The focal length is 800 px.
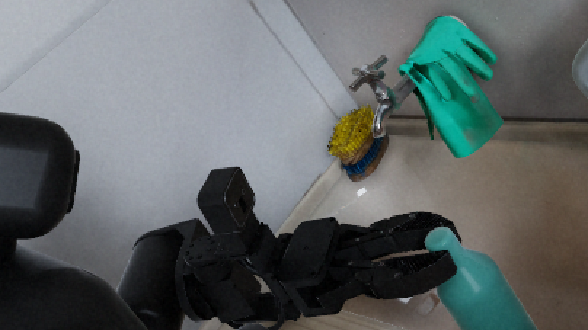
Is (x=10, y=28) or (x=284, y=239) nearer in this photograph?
(x=284, y=239)

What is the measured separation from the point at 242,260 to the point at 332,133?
64.6 cm

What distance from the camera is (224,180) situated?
0.742 metres

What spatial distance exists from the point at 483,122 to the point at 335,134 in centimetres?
34.6

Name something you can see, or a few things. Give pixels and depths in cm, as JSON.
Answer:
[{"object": "green rubber glove", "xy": [463, 124], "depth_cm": 108.4}, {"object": "chrome tap", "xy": [386, 109], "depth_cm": 103.4}, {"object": "yellow bristled brush", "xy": [358, 140], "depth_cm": 135.2}]

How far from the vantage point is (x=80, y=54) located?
3.779ft

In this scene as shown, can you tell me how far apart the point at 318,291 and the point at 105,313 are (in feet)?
0.946

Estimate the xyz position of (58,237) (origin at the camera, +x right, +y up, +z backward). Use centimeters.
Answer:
(-31.9, -9.8, -115.3)

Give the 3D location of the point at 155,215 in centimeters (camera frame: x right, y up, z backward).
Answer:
(-20.5, -7.5, -123.3)

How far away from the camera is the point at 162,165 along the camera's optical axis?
48.61 inches

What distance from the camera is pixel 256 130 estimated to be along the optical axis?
1.328m

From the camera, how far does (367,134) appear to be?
1.371m

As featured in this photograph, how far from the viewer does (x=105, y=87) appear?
1.176m

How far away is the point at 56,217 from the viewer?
1.711 ft

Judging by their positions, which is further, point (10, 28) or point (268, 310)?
point (10, 28)

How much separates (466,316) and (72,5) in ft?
2.376

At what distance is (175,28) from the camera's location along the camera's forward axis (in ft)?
4.042
